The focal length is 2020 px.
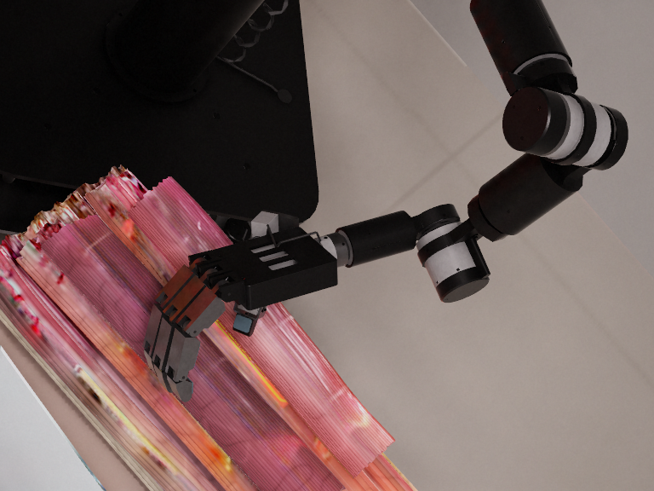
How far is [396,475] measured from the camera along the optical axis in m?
2.644

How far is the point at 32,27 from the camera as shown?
330.5 centimetres

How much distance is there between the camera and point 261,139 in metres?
3.439

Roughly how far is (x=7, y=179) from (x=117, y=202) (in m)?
0.761

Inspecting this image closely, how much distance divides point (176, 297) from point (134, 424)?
0.777 ft

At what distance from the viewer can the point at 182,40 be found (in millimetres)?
3241

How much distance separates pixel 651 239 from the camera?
14.064ft

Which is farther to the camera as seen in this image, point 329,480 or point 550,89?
point 329,480

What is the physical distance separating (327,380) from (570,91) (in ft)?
1.750

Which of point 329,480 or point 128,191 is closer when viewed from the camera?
point 329,480

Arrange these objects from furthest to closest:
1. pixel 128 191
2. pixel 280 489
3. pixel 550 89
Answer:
pixel 128 191
pixel 280 489
pixel 550 89

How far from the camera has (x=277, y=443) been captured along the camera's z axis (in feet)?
8.102

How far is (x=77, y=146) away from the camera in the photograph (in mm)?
3239

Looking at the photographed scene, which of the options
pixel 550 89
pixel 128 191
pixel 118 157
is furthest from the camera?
pixel 118 157

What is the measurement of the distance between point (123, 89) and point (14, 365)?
885 mm

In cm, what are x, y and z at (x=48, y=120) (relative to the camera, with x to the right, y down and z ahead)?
(-44.6, -20.0, 323.4)

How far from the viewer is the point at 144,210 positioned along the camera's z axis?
259.8 centimetres

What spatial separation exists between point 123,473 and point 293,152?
3.212ft

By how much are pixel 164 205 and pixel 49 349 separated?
0.237m

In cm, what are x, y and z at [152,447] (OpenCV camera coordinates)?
(-21.9, 25.3, 252.3)

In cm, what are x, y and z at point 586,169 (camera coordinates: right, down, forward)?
(30.0, -8.8, 233.1)

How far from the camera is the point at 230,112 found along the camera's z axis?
3431 mm
